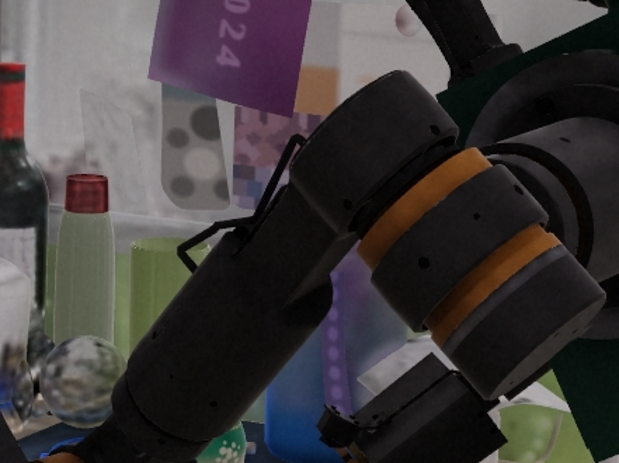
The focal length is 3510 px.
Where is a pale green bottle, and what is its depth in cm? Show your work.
Position in the image: (79, 257)
Edge pixels: (56, 260), (114, 260)
Apparent span = 114 - 56 = 58 px
Actual span ≈ 5.0 cm
Distance from the camera = focal length · actual span / apparent span = 3510 · 5.0 / 58 = 302.6 cm
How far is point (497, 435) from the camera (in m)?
2.491
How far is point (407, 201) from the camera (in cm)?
180.6
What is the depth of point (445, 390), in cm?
252.1
